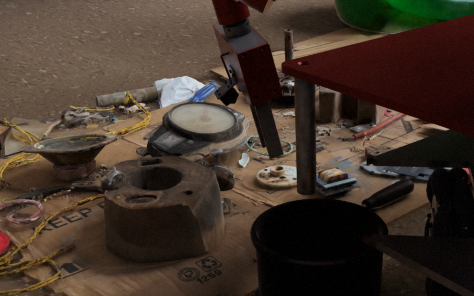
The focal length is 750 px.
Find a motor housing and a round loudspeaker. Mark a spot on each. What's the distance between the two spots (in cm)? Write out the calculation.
Motor housing: pixel (177, 200), depth: about 87.8 cm
Round loudspeaker: pixel (65, 157), depth: about 109.9 cm
Offset across the image: about 18.9 cm
Depth offset = 109.9 - 87.8 = 22.1 cm
Distance = sqrt(offset across the image^2 + depth offset^2) = sqrt(18.9^2 + 22.1^2) = 29.1 cm
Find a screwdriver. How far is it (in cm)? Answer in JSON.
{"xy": [376, 200], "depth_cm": 98.4}
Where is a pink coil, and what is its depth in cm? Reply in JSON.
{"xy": [21, 201], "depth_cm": 103.3}
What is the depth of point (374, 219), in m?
0.75
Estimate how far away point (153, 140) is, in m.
1.10
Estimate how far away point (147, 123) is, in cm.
134.0
